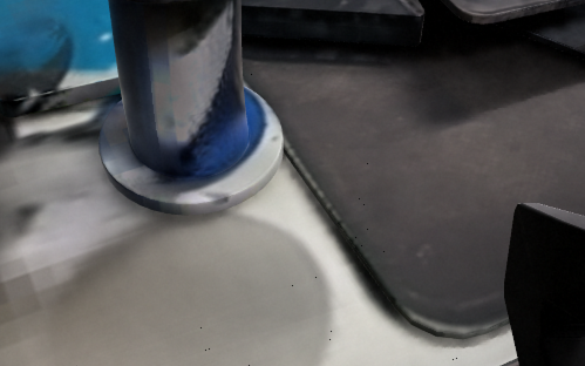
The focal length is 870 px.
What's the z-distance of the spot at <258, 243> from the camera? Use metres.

~0.189 metres

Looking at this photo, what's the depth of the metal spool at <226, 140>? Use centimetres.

~19.4 centimetres

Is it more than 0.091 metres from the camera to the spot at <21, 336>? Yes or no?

yes

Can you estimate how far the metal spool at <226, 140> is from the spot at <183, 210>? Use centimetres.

~1.8 centimetres

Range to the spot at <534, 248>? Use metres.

~0.105 metres

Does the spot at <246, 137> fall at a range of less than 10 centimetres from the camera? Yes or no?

no

